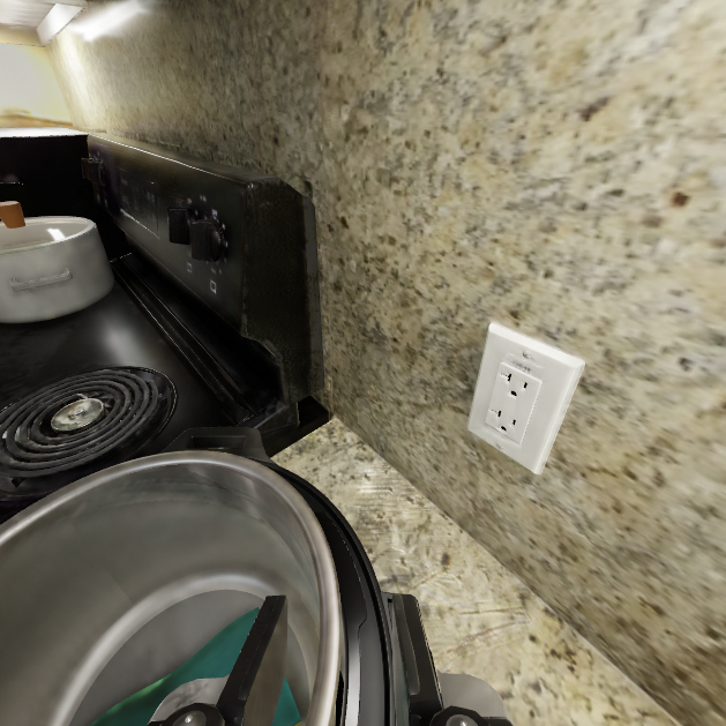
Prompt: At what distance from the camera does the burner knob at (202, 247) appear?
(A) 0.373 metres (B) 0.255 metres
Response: A

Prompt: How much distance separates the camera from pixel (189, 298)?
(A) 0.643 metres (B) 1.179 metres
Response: A

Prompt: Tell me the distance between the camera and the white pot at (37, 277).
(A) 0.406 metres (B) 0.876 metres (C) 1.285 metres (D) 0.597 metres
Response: D

